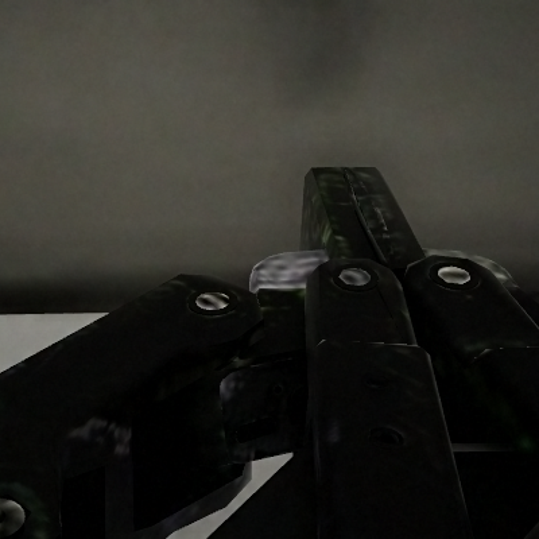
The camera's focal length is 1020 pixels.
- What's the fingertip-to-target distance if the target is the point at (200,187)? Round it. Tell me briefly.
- Close to 3 cm.
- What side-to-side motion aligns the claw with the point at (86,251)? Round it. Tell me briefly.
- 5 cm left or so.
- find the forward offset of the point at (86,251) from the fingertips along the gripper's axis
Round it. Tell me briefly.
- About 4 cm, forward only.
